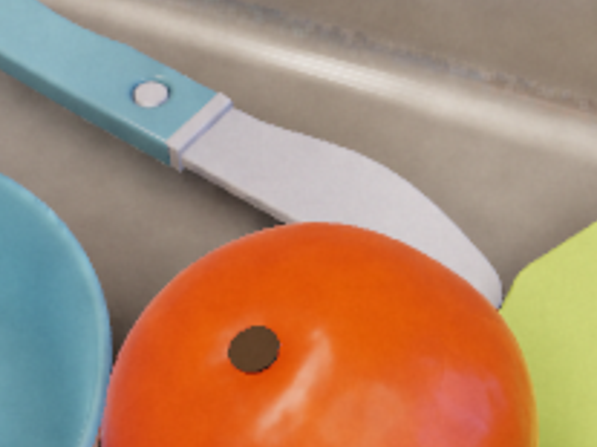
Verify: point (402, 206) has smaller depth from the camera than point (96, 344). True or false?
False.
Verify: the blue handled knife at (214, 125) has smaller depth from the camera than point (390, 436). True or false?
False.
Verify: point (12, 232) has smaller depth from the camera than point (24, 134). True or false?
True.
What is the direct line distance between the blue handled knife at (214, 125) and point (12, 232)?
About 5.1 cm.
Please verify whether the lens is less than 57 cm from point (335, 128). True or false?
True.
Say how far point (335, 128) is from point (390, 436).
Best guess: 9.8 cm.
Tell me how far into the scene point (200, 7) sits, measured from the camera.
Approximately 24.5 cm.
